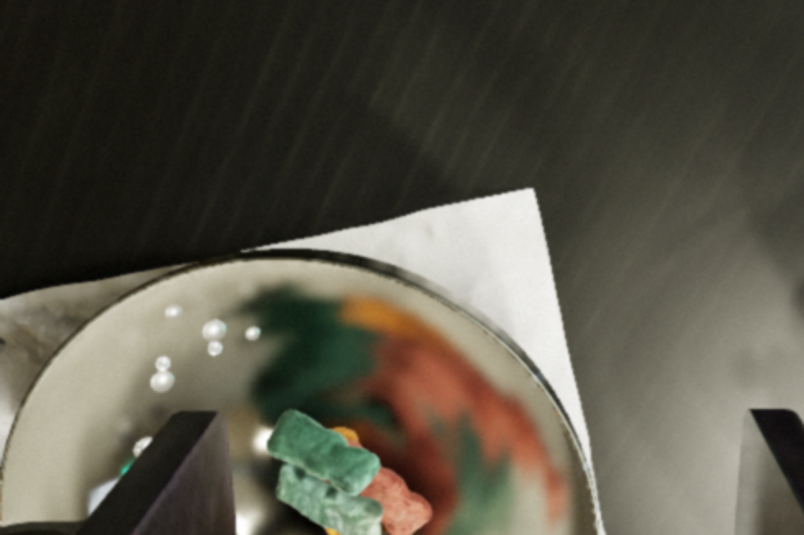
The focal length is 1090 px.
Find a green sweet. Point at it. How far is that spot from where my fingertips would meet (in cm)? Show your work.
Where the fingertips would meet: at (487, 457), depth ≈ 15.6 cm
Green sweet: at (359, 472), depth ≈ 25.4 cm
Forward = object depth − fingertip depth = 25.4 − 15.6 = 9.8 cm
Right of the fingertips ≈ -3.3 cm
Down from the fingertips ≈ 1.2 cm
Total distance = √(forward² + right² + down²) = √(9.8² + (-3.3)² + 1.2²) = 10.4 cm
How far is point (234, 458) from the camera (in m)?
0.274
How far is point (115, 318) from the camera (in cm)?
22.2
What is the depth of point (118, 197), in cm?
26.2
